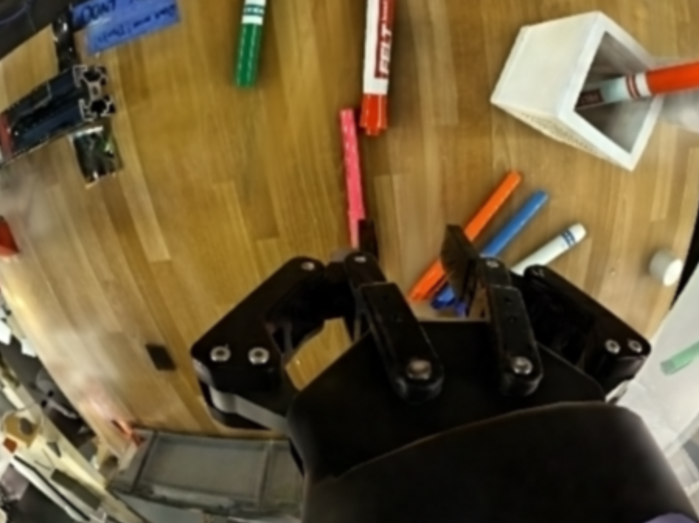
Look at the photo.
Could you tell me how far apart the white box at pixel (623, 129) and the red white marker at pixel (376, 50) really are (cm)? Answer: approx 16.5 centimetres
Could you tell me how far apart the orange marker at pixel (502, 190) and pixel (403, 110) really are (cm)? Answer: approx 9.8 centimetres
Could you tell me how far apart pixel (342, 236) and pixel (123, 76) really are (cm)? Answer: approx 22.6 centimetres
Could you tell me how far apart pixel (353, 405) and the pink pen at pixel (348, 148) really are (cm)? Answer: approx 19.7 centimetres
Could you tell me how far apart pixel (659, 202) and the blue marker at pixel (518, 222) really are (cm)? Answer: approx 18.2 centimetres
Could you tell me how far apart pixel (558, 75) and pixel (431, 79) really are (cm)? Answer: approx 9.9 centimetres
